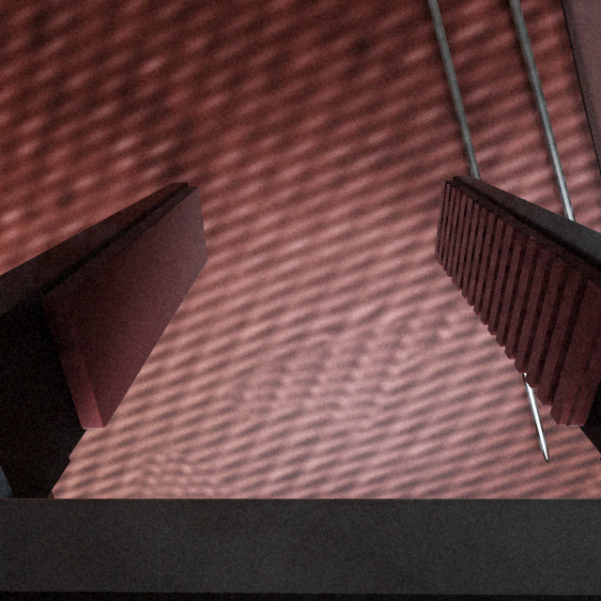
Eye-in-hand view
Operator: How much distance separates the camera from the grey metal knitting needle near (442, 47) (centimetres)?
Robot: 12.1 centimetres.
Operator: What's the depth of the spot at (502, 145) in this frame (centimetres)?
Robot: 13.0 centimetres.
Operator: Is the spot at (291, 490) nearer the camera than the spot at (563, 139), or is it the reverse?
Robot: The spot at (563, 139).
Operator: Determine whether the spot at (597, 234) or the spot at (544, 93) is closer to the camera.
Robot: The spot at (597, 234).
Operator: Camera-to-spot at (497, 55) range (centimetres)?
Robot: 12.4 centimetres.
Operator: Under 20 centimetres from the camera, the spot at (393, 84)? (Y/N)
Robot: Y.
